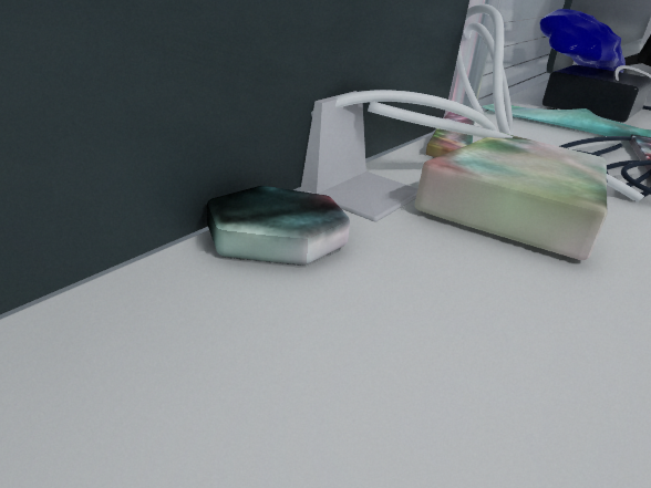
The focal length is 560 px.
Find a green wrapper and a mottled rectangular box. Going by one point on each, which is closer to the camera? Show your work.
Green wrapper: pixel (580, 115), depth: about 48.8 cm
Mottled rectangular box: pixel (540, 214), depth: about 27.0 cm
Compare the depths: 27.0 < 48.8
Answer: mottled rectangular box
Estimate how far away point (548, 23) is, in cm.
51.3
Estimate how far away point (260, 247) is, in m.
0.24
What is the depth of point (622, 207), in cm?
34.2
